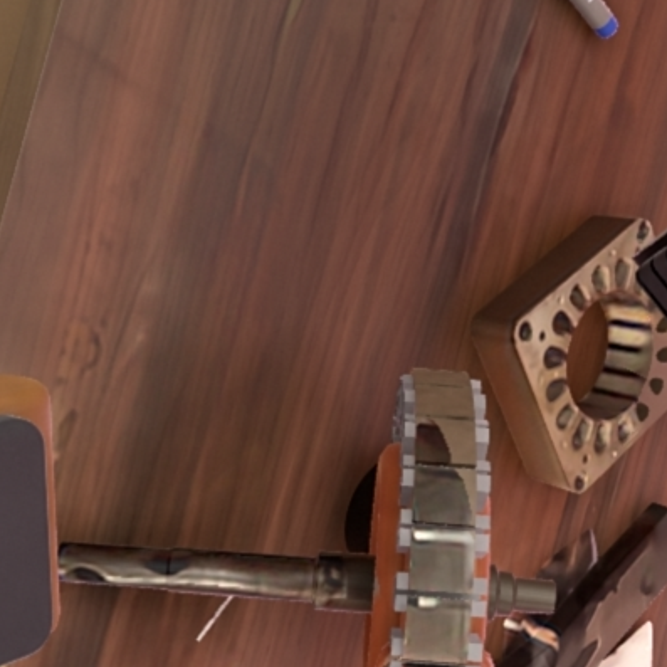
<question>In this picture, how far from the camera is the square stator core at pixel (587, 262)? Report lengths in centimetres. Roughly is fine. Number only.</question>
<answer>41</answer>
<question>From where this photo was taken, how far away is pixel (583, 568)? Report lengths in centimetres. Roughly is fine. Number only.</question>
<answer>47</answer>
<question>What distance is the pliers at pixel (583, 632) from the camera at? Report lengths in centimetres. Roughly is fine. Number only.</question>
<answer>46</answer>
